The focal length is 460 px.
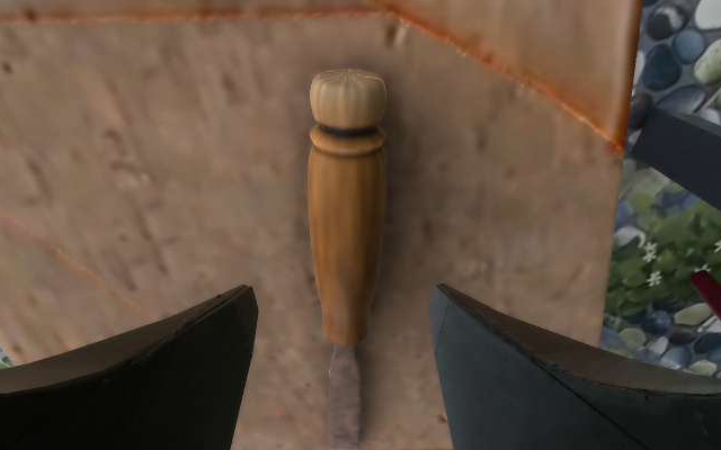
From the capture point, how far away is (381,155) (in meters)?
0.115

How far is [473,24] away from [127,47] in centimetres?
8.8

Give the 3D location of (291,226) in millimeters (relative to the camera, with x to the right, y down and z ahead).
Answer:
(-22, 1, 143)

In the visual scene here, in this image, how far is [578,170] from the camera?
136mm

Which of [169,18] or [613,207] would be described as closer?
[169,18]

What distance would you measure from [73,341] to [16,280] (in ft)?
0.095

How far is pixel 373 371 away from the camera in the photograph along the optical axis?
174 mm

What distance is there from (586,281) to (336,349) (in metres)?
0.089

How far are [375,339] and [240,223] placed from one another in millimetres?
65

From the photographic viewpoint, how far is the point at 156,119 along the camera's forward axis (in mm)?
126

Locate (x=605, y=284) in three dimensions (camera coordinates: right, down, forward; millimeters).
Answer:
(84, 20, 157)

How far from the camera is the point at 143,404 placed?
0.062 metres

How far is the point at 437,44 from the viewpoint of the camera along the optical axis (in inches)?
4.66

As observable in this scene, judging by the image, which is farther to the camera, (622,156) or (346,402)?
(346,402)

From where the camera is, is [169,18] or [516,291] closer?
[169,18]

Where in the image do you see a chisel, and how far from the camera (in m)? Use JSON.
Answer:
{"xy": [357, 140], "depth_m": 0.109}

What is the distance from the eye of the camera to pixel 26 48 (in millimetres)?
116

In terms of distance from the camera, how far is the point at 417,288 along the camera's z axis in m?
0.156
